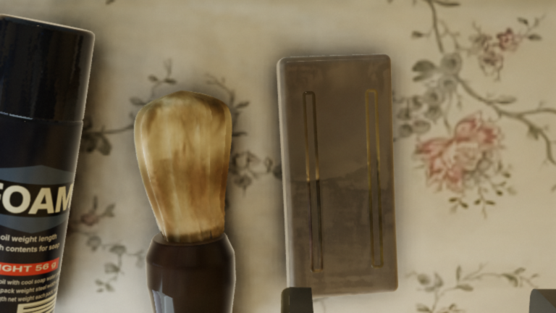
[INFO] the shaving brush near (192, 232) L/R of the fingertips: left
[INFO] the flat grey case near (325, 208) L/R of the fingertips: left
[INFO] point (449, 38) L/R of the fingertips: right
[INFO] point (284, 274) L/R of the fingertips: left
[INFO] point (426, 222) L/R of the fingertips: right
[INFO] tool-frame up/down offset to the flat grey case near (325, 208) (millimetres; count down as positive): -3
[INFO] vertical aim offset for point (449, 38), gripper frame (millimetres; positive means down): -68
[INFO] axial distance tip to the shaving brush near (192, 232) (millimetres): 77
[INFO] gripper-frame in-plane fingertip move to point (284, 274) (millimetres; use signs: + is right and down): (-33, 29)
